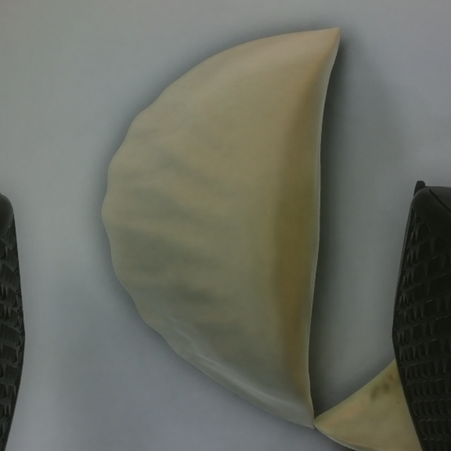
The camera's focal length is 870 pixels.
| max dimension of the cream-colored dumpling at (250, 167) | 2 inches |
